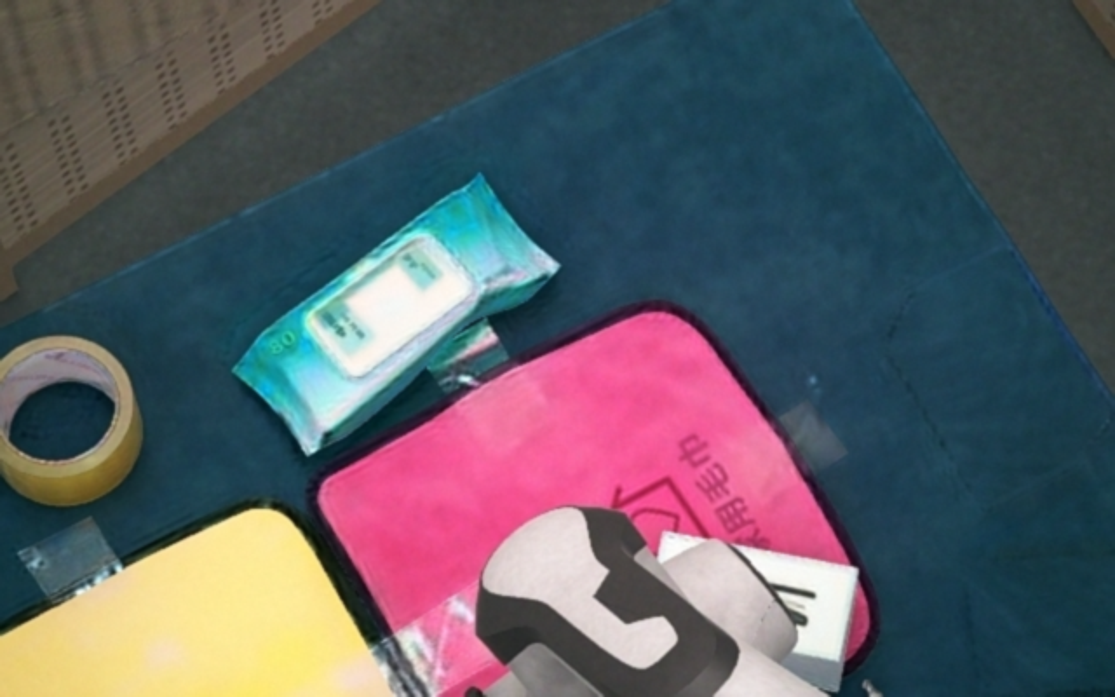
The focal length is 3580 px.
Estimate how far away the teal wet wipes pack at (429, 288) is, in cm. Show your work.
True span: about 20.6 cm
Opposite edges: (272, 407), (515, 225)
Apparent span = sqrt((515 - 272)^2 + (407 - 225)^2) = 304 px
Depth = focal length * true span / apparent span = 3580 * 20.6 / 304 = 242.6 cm
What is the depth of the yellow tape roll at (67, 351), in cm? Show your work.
True span: about 11.0 cm
Opposite edges: (71, 336), (71, 504)
Apparent span = 504 - 336 = 168 px
Depth = focal length * true span / apparent span = 3580 * 11.0 / 168 = 234.4 cm
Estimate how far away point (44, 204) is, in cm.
313.5
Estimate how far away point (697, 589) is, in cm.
193.3
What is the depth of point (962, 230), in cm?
242.4
